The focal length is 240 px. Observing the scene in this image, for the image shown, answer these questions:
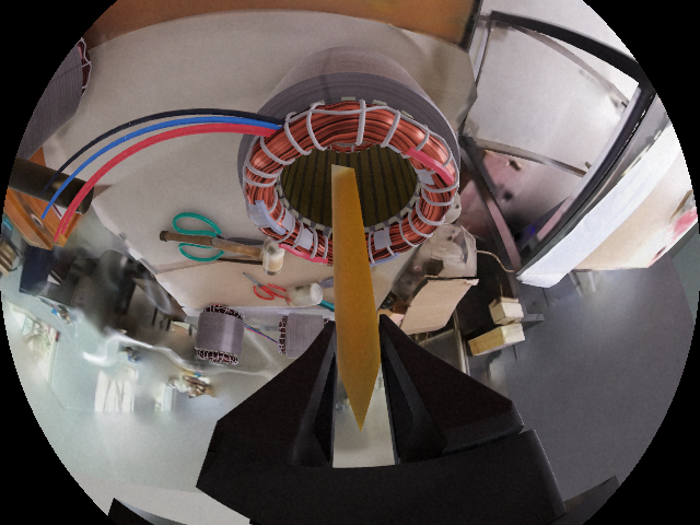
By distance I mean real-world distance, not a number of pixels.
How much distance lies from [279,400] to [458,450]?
0.135 ft

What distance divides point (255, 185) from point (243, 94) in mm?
160

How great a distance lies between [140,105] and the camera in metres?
0.163

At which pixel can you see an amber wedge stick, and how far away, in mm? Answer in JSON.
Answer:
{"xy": [352, 243], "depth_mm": 135}

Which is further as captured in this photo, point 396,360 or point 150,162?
point 150,162

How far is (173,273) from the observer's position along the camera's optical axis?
0.519 m

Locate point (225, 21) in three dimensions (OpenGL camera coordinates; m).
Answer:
(-0.114, 0.222, -0.120)

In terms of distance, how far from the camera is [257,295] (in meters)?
0.608

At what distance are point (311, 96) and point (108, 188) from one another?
0.442 m

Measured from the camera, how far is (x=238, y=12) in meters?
0.116

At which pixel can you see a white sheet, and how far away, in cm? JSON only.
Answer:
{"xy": [603, 214], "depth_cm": 32.0}

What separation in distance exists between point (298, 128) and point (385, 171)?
0.125 meters

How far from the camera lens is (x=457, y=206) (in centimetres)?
98.8

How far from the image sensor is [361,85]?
9.3 centimetres

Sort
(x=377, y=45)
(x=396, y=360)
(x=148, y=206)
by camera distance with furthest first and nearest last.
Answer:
(x=148, y=206), (x=377, y=45), (x=396, y=360)

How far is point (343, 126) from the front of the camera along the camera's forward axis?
0.090m

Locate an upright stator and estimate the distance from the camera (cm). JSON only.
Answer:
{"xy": [226, 331], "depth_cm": 65.5}

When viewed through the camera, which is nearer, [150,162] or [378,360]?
[378,360]

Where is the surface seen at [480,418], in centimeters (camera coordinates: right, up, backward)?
(2.5, -3.0, -3.5)

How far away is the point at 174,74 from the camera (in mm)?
151
